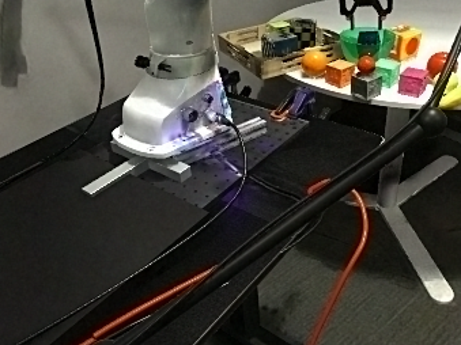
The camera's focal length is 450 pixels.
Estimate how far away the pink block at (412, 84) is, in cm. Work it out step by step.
Actual size ~ 7.1 cm
Edges: (410, 96), (415, 68)
Size in the image = sqrt((415 - 410)**2 + (96 - 68)**2) = 28 px
Depth = focal length * actual size / size in the image = 450 * 7.1 / 28 = 114.1 cm
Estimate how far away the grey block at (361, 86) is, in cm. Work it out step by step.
Actual size ~ 7.6 cm
Edges: (350, 86), (382, 86)
Size in the image = 382 - 350 = 32 px
Depth = focal length * actual size / size in the image = 450 * 7.6 / 32 = 106.9 cm
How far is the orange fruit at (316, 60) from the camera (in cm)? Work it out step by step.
Actual size ~ 6.9 cm
Edges: (304, 73), (323, 54)
Size in the image = sqrt((323 - 304)**2 + (73 - 54)**2) = 27 px
Depth = focal length * actual size / size in the image = 450 * 6.9 / 27 = 115.0 cm
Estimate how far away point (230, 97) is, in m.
1.053
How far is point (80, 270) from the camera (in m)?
0.588
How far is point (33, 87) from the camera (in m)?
1.445
